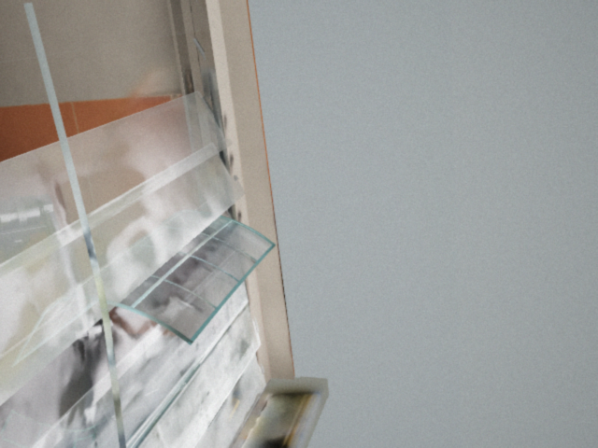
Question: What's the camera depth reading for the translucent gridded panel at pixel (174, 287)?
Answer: Measured from the camera, the translucent gridded panel at pixel (174, 287) is 825 millimeters away.

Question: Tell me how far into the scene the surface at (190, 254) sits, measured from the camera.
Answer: The surface at (190, 254) appears at a camera distance of 908 millimeters.

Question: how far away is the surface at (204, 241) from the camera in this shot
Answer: Seen from the camera, the surface at (204, 241) lies at a depth of 955 millimeters.

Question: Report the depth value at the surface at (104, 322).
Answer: In this image, the depth of the surface at (104, 322) is roughly 654 millimeters.

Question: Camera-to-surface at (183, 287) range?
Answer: The surface at (183, 287) sits 828 millimeters from the camera.

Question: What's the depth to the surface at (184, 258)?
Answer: Along the camera's viewing axis, the surface at (184, 258) is 894 millimeters out.

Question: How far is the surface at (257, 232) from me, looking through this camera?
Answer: From the viewpoint of this photo, the surface at (257, 232) is 1048 millimeters away.

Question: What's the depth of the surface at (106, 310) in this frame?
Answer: Seen from the camera, the surface at (106, 310) lies at a depth of 653 millimeters.

